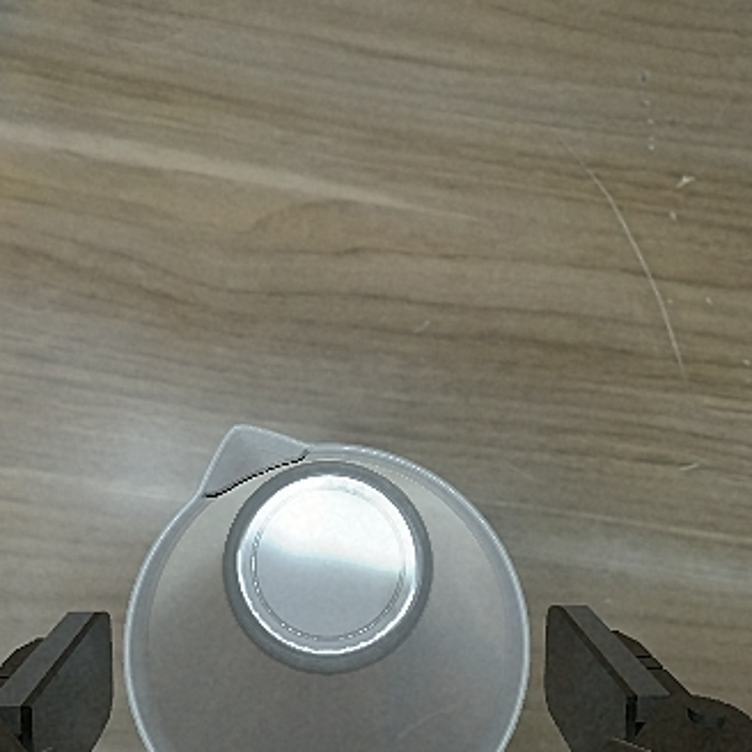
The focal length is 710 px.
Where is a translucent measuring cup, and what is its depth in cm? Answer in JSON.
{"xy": [294, 588], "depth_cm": 22.5}
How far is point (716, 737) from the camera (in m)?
0.09
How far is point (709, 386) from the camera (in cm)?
23.5
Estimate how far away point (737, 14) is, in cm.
24.2
